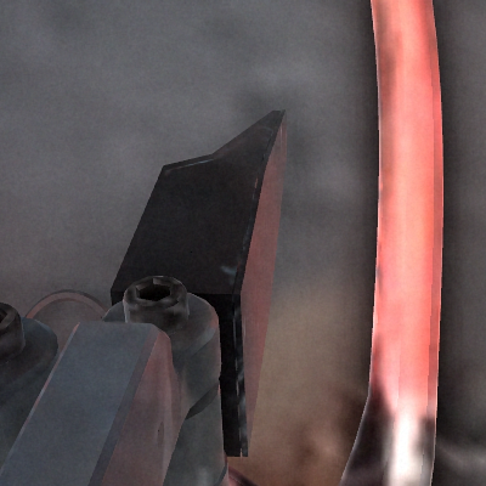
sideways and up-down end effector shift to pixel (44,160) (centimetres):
left 6.3 / down 1.4
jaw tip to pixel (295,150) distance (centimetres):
2.7
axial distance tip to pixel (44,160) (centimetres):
1.5
